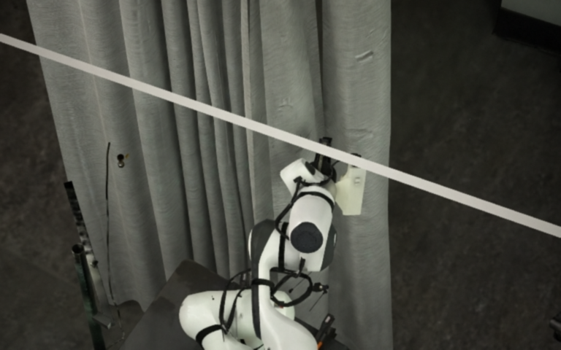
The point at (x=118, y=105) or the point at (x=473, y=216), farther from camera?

point at (x=473, y=216)

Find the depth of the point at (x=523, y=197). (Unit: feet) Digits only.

18.5

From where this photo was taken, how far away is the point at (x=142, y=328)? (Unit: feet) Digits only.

14.9

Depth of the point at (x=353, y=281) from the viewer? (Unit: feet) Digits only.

15.9

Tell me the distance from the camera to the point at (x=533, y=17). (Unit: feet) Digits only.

18.8

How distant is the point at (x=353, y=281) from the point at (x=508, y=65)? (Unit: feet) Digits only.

4.3

